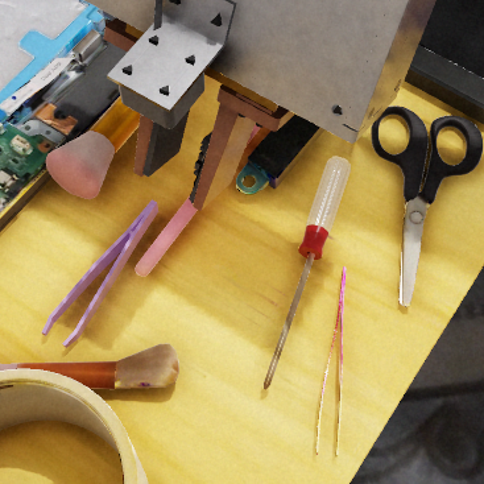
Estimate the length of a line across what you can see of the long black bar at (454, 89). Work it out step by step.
Physical size ≈ 2.0 cm
Endpoints: (447, 103), (465, 69)
Size in the image = √((465 - 447)² + (103 - 69)²) = 38 px
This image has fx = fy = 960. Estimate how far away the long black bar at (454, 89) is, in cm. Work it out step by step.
Depth = focal length · physical size / size in the image = 960 · 2.0 / 38 = 50.5 cm
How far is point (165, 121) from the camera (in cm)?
34.7
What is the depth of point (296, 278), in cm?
43.4
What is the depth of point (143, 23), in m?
0.366
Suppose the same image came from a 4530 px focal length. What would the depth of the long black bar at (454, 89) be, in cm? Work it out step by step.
Depth = focal length · physical size / size in the image = 4530 · 2.0 / 38 = 238.4 cm
